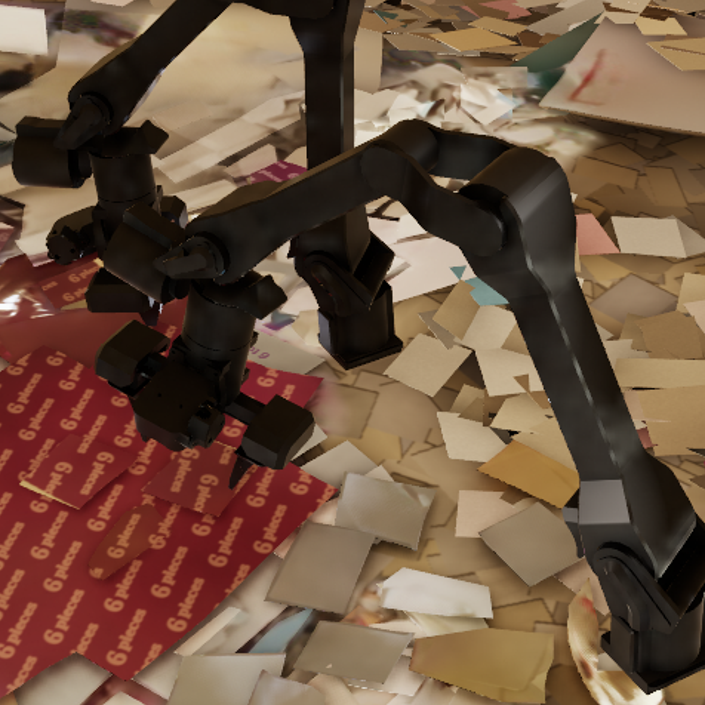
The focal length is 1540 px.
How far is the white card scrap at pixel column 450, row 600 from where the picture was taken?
129 centimetres
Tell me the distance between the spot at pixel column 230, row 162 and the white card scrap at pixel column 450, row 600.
86 centimetres
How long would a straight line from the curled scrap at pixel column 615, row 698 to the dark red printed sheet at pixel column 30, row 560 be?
52 centimetres
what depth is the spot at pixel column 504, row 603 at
130 centimetres
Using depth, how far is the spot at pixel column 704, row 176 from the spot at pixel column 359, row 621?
87 centimetres
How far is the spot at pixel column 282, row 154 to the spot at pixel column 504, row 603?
86 centimetres
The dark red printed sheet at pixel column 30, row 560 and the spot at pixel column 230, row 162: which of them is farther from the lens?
the spot at pixel column 230, row 162
